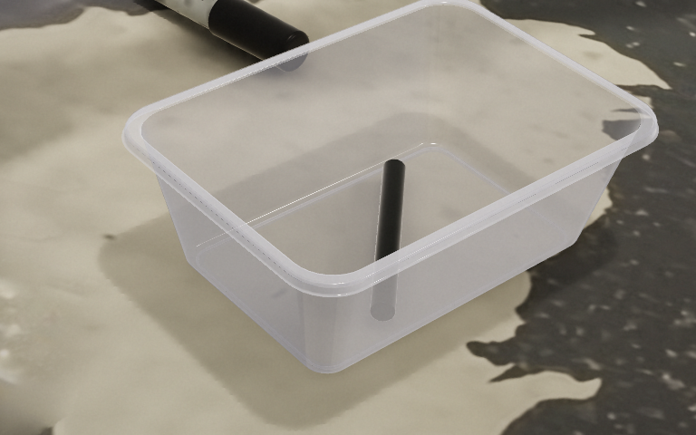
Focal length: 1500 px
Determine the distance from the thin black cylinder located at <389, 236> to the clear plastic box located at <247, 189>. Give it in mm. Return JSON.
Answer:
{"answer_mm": 56}
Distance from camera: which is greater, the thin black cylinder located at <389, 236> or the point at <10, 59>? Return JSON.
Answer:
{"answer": "point at <10, 59>"}
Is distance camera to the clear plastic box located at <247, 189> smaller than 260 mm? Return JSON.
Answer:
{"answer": false}
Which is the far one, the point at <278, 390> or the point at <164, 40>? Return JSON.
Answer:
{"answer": "point at <164, 40>"}
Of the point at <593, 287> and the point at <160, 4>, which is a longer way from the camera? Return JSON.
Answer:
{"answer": "point at <160, 4>"}
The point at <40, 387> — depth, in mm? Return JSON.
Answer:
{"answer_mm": 488}
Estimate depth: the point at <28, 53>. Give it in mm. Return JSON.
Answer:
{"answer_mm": 650}
